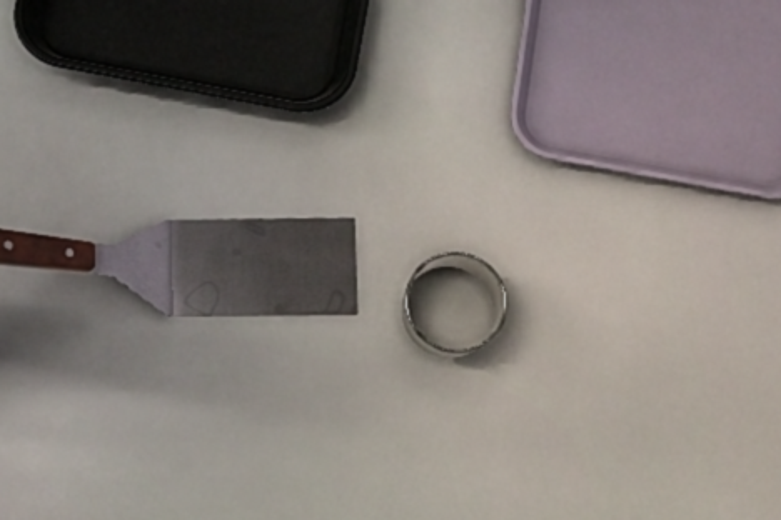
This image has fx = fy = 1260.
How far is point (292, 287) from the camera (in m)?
0.88
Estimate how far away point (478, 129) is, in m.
0.91
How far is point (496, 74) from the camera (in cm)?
92.0
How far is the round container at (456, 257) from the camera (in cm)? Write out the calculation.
Real size ≈ 7.2 cm
Edges: (402, 305), (507, 305)
Size in the image = 507 - 402 = 105 px
Depth = focal length * real size / size in the image = 1260 * 7.2 / 105 = 86.4 cm
